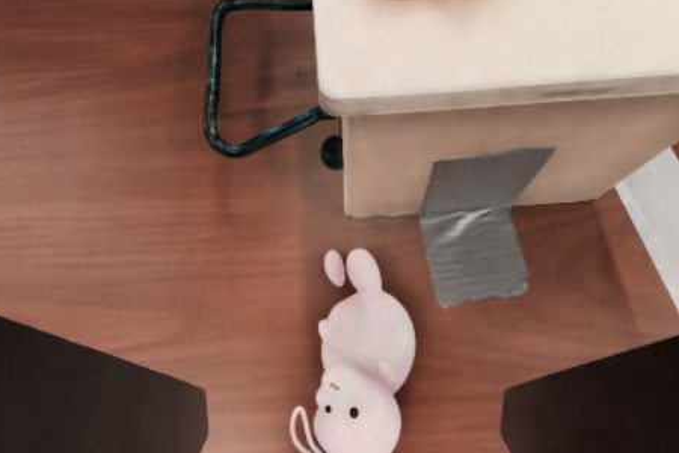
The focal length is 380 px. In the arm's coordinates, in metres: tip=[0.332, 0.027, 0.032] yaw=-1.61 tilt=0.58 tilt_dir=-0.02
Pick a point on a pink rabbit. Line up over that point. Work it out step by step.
Pink rabbit: at (368, 416)
Spot straight below the gripper: (351, 392)
Offset right in the image ≈ 0.006 m
Offset up in the image ≈ -0.008 m
Image right, in the arm's axes = (cos(yaw), sin(yaw)) = (cos(-1.61), sin(-1.61)) = (-0.039, -0.999)
Image up, in the arm's axes = (-sin(yaw), cos(yaw)) = (0.999, -0.039)
Move = offset right · image right + offset up · image up = 0.006 · (-0.039, -0.999) + (-0.008) · (0.999, -0.039) = (-0.008, -0.006) m
Goal = tip + move = (0.332, 0.027) + (-0.008, -0.006) = (0.324, 0.021) m
Length of the move = √((-0.008)² + (-0.006)²) = 0.010 m
Lined up to begin with (within 0.02 m)? 0.010 < 0.02, so yes
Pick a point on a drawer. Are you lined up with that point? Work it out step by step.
Drawer: at (231, 2)
Spot straight below the gripper: (351, 392)
Offset right in the image ≈ -0.064 m
Offset up in the image ≈ 0.197 m
Image right, in the arm's axes = (cos(yaw), sin(yaw)) = (cos(-1.61), sin(-1.61)) = (-0.039, -0.999)
Image up, in the arm's axes = (-sin(yaw), cos(yaw)) = (0.999, -0.039)
Move = offset right · image right + offset up · image up = -0.064 · (-0.039, -0.999) + 0.197 · (0.999, -0.039) = (0.199, 0.056) m
Goal = tip + move = (0.332, 0.027) + (0.199, 0.056) = (0.531, 0.083) m
Length of the move = √(0.199² + 0.056²) = 0.207 m
Lined up (within 0.02 m)? 0.207 ≥ 0.02, so no
